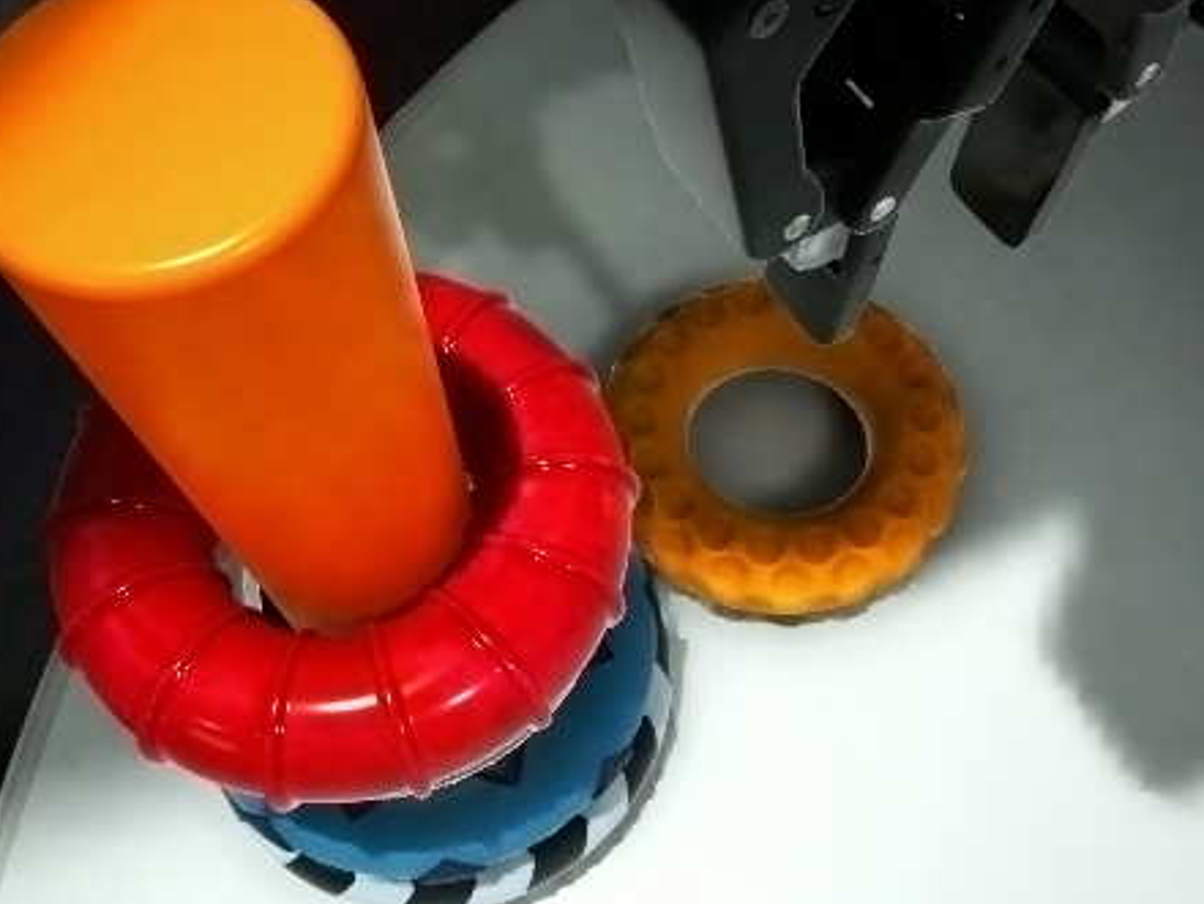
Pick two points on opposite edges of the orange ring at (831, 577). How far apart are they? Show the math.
Actual span ≈ 8.3 cm
Opposite edges: (754, 279), (825, 608)
Span in pixels = √((825 − 754)² + (608 − 279)²) = 337 px
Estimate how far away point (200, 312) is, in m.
0.116
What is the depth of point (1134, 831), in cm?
27.7
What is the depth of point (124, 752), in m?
0.295
